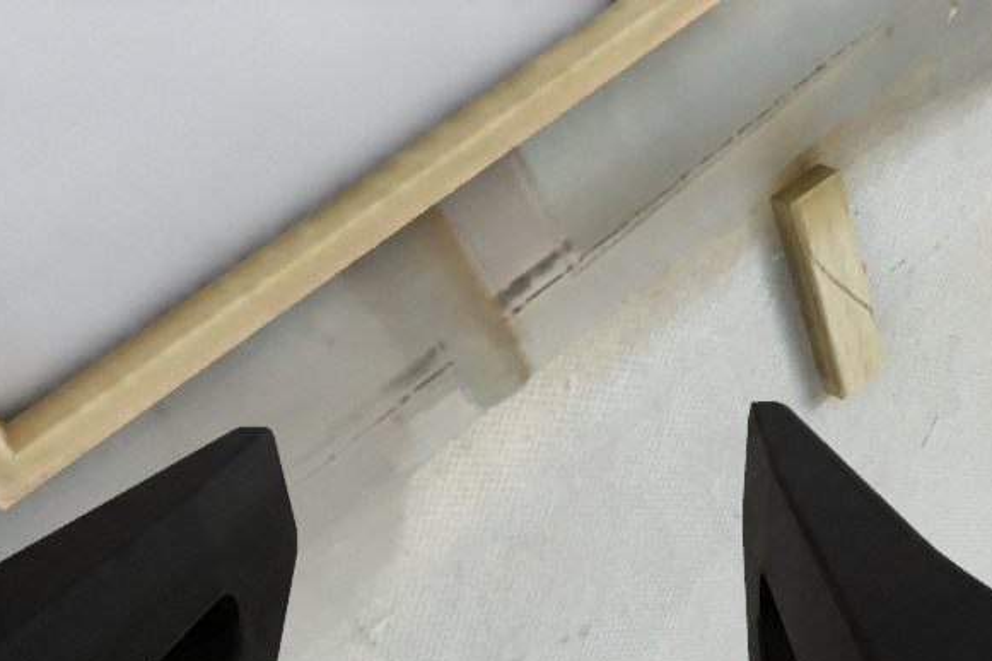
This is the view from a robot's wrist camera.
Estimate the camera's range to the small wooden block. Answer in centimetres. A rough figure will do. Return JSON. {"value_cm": 26}
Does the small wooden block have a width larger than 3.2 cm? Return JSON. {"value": false}
